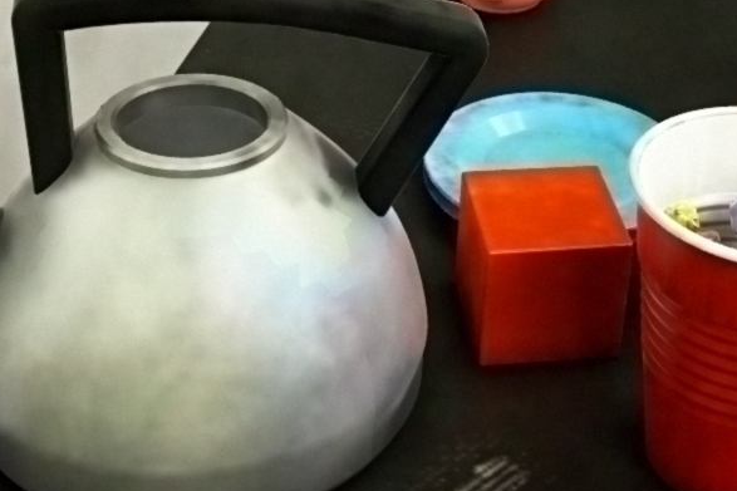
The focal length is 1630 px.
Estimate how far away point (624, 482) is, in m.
0.473
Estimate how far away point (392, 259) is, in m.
0.467
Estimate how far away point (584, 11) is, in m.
0.735
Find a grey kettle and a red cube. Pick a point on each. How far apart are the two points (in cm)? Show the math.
Grey kettle: at (187, 319), depth ≈ 42.3 cm
Red cube: at (516, 289), depth ≈ 50.1 cm
Gap in the image plane ≈ 8.6 cm
Depth gap = 50.1 − 42.3 = 7.8 cm
Distance = √(gap in the image plane² + depth gap²) = √(8.6² + 7.8²) = 11.6 cm
